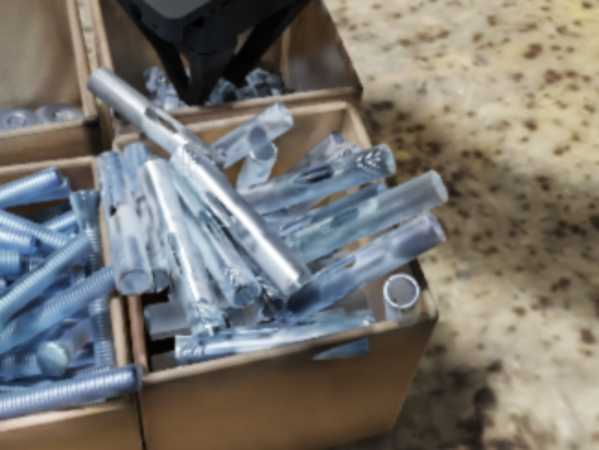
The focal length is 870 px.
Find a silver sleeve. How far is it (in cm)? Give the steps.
Location: (273, 262)
Endpoints: (179, 147), (301, 287)
Span in pixels = sqrt((301 - 179)^2 + (287 - 147)^2) = 186 px
True span: about 7.0 cm
Distance from the camera = focal length * true span / span in pixels = 870 * 7.0 / 186 = 32.7 cm
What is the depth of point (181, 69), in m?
0.428
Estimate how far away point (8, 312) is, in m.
0.307
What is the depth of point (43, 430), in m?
0.294
